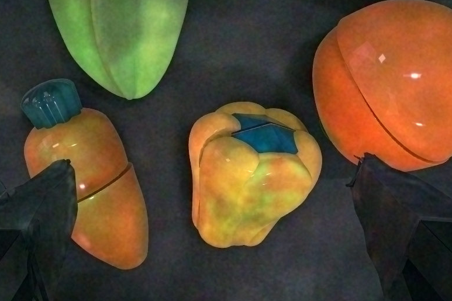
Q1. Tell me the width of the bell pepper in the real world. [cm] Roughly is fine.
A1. about 5 cm

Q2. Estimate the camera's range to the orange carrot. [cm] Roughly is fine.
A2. about 19 cm

